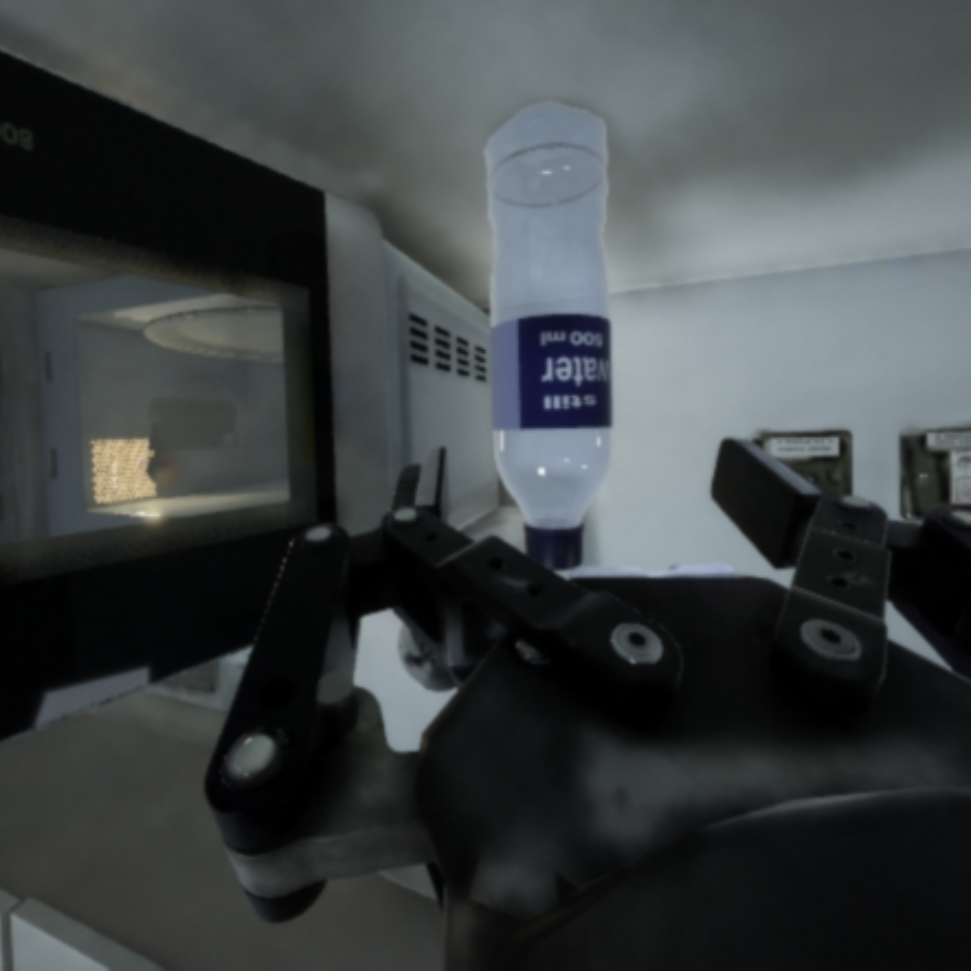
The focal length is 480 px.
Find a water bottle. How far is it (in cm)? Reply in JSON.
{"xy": [541, 449], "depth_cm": 22.3}
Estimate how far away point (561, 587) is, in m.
0.077
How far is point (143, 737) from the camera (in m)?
0.812
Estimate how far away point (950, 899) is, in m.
0.027
